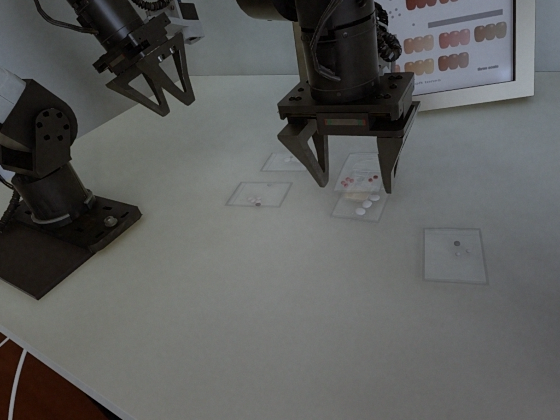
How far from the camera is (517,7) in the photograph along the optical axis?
456 mm

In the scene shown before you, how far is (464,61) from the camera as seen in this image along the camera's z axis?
48.7cm

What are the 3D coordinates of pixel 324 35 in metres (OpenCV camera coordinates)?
(0.033, -0.129, 0.296)

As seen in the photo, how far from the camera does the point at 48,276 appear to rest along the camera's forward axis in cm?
39.5

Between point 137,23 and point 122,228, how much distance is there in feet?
0.776

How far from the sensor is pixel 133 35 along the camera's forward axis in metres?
0.431

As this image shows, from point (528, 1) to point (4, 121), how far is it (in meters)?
0.570

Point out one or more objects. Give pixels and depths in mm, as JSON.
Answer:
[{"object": "clear packet", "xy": [357, 178], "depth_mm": 396}]

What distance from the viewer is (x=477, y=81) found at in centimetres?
49.2

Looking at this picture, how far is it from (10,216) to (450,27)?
1.913ft

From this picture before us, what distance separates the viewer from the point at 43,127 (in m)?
0.402

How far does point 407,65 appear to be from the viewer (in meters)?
0.500

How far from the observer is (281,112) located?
0.337 meters

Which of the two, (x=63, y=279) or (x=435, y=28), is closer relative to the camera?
(x=63, y=279)

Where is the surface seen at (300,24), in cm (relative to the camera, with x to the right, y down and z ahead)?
(1.5, -13.9, 29.8)

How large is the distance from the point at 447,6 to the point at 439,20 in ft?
0.055

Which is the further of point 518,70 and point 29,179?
point 518,70
